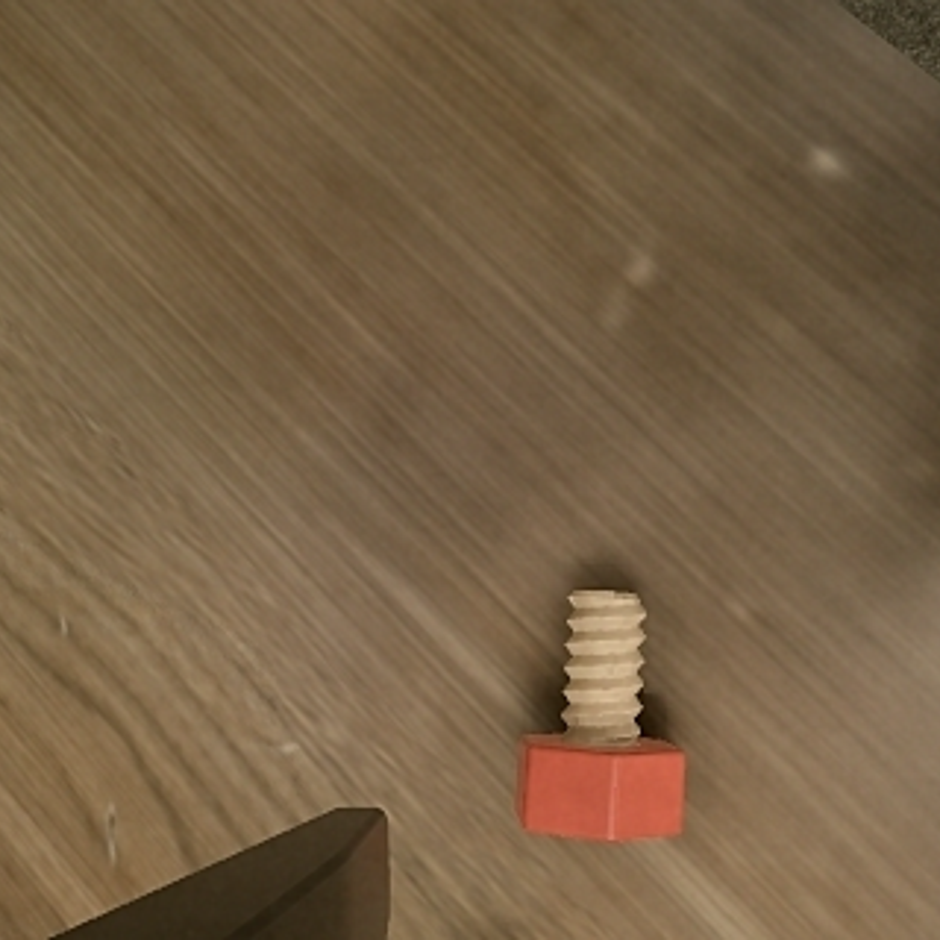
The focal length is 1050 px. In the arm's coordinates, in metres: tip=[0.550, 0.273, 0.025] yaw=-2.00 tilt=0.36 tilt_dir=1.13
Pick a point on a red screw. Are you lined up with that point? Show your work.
Red screw: at (627, 800)
Spot straight below the gripper: (885, 651)
Error right in the picture ≈ -0.033 m
Error up in the picture ≈ -0.019 m
Picture right, in the arm's axes = (cos(yaw), sin(yaw)) = (cos(-2.00), sin(-2.00)) = (-0.416, -0.909)
Picture up, in the arm's axes = (-sin(yaw), cos(yaw)) = (0.909, -0.416)
Move = error right · picture right + error up · picture up = -0.033 · (-0.416, -0.909) + (-0.019) · (0.909, -0.416) = (-0.004, 0.038) m
Goal = tip + move = (0.550, 0.273) + (-0.004, 0.038) = (0.546, 0.311) m
Length of the move = √((-0.004)² + 0.038²) = 0.038 m
Lined up (within 0.02 m)? 0.038 ≥ 0.02, so no
